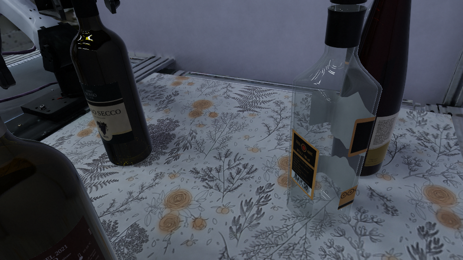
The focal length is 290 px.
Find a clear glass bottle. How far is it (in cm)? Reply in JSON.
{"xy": [341, 112], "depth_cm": 25.4}
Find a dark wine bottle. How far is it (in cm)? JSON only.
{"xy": [116, 82], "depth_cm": 40.5}
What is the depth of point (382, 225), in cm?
36.0
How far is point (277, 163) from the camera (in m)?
0.468
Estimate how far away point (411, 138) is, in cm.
50.1
